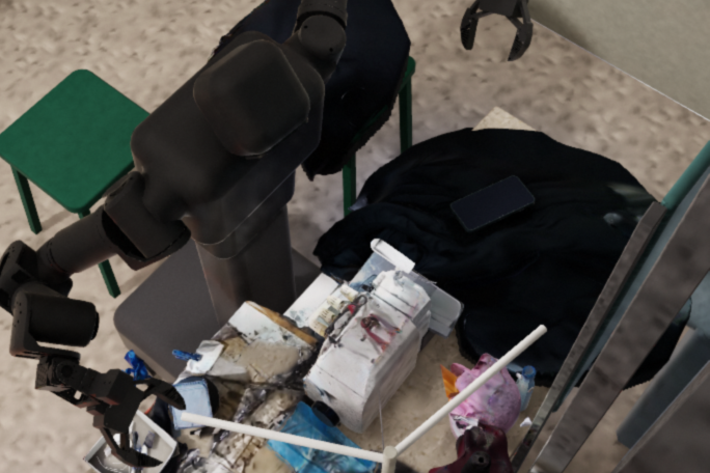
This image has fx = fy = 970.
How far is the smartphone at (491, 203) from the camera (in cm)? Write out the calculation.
True size ≈ 16.2 cm
Endpoints: (457, 219), (527, 187)
Size in pixels = √((527 - 457)² + (219 - 187)²) = 77 px
Depth = focal length × true size / size in pixels = 970 × 16.2 / 77 = 204.1 cm
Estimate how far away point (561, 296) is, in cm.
183.0
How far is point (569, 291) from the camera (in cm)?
183.5
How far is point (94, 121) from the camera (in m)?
2.54
